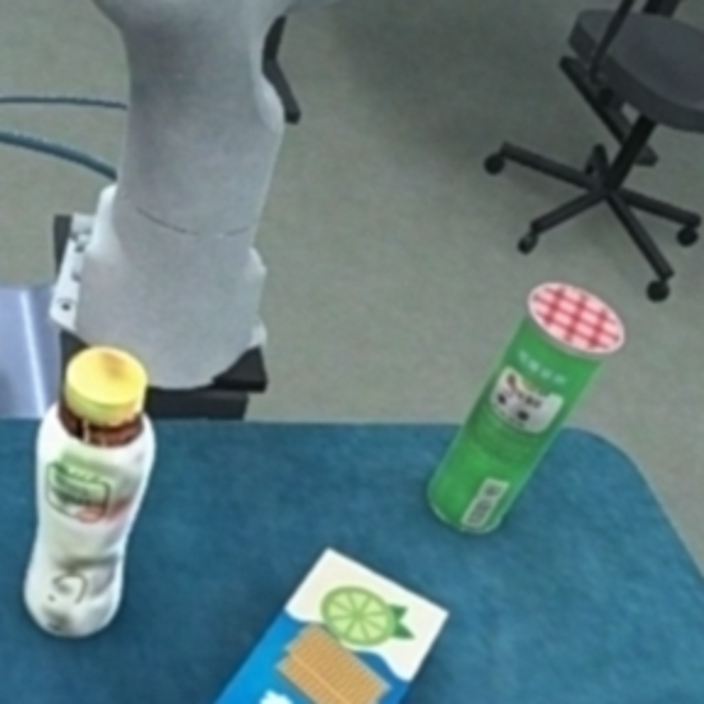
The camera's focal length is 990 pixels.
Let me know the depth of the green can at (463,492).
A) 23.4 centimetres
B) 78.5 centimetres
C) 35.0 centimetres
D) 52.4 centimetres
B

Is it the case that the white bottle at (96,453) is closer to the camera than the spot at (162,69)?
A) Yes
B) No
A

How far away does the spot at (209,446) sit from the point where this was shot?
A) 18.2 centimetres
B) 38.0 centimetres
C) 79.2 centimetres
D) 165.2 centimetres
C

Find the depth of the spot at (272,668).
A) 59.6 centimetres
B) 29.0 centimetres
A

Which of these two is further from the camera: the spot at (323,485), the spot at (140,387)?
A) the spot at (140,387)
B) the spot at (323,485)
B

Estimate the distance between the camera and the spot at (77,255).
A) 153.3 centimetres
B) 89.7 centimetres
B

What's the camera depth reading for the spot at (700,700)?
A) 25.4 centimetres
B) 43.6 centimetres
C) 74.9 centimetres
C

